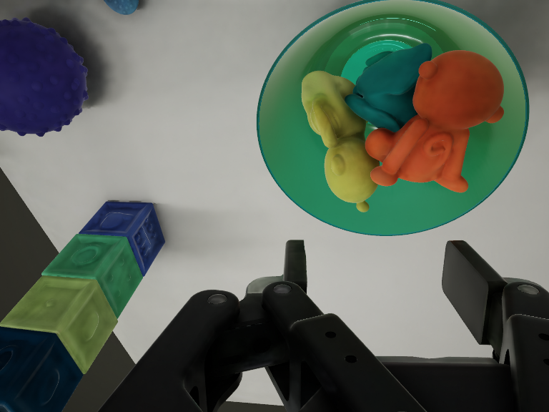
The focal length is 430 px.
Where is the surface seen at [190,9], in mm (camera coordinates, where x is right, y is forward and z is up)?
(-61, 310, 142)

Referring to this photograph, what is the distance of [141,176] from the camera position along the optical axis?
41.5 cm

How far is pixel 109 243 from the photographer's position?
15.28 inches

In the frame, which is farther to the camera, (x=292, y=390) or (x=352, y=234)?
(x=352, y=234)

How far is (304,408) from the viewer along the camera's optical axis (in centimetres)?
8.4

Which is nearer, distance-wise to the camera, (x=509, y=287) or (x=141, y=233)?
(x=509, y=287)

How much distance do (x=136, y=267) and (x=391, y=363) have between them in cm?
35.2

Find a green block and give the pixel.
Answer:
(84, 251)

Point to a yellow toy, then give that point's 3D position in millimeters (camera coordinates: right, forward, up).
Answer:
(327,98), at (34, 277, 70)

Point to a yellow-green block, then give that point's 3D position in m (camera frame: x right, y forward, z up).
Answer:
(80,319), at (-0.152, 0.335, -0.089)

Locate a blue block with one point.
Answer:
(142, 242)

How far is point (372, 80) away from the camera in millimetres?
277

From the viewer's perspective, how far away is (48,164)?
431 millimetres

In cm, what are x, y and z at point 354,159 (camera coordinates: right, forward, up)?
(5.2, 27.6, 3.0)

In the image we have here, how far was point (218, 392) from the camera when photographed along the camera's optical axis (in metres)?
0.12

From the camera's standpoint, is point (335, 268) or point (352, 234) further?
point (335, 268)

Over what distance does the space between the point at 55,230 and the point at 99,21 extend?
26.2 cm

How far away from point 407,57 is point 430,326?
30.4 cm

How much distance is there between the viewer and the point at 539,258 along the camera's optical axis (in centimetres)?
37.5

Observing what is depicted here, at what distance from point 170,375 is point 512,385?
0.07 meters

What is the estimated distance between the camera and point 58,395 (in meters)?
0.32
